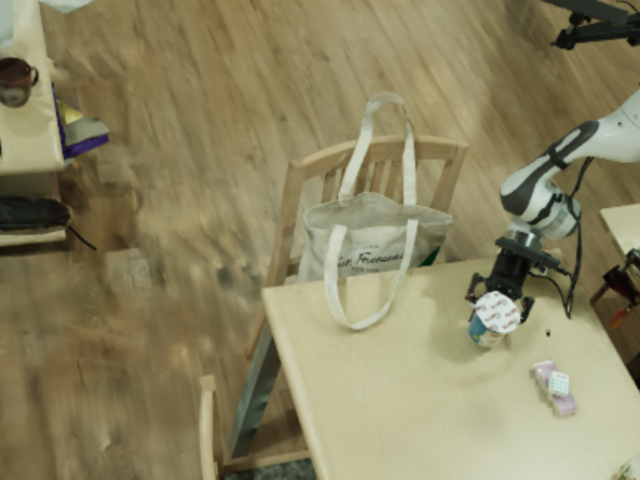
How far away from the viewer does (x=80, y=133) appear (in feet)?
8.985

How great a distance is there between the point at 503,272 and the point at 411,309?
0.703 ft

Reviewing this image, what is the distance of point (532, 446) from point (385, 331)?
0.380 m

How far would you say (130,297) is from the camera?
2651 millimetres

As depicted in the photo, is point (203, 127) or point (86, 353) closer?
point (86, 353)

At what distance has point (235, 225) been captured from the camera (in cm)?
291.3

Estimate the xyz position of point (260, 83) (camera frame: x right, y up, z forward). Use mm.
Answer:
(-233, 618, 3371)

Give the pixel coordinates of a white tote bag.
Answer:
(336, 241)

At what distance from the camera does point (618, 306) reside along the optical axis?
3.063m

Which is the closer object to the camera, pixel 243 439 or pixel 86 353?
pixel 243 439

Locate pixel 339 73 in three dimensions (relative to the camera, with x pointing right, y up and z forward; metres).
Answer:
(0.079, 0.686, 3.510)

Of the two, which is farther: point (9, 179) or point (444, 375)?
point (9, 179)

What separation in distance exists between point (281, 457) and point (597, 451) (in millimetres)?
697

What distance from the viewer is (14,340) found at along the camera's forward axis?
2.480 meters

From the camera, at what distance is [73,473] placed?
7.497 feet

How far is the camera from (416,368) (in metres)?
1.796

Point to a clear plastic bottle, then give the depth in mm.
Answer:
(636,470), 1669 mm

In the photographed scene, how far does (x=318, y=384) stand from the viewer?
1722mm

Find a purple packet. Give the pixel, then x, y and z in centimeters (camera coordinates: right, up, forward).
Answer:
(549, 365), at (49.3, -27.0, 184.7)

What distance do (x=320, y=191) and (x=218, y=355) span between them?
2.577ft
